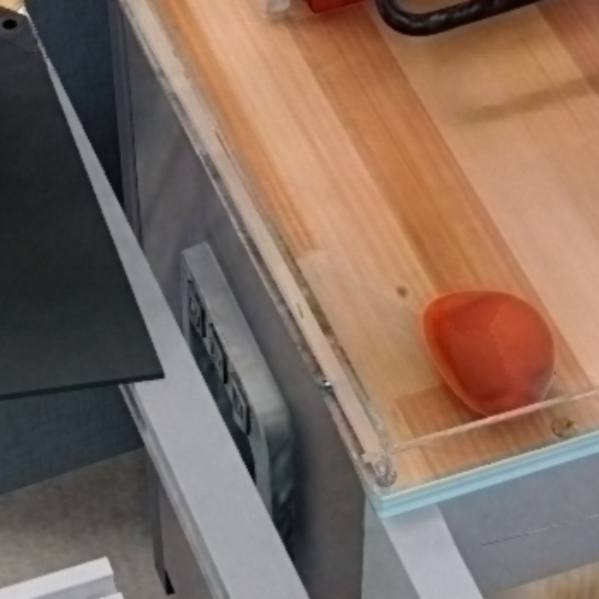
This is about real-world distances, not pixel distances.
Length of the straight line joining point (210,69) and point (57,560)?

56.5 cm

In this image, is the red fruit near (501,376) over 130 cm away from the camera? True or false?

false

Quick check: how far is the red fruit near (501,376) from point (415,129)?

14.6 cm

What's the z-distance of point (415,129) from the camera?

78.2 cm

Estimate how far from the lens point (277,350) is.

83.5 cm

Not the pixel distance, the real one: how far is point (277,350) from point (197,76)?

11.1 cm

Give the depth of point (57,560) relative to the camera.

130.1 cm

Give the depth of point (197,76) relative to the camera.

80.1 cm

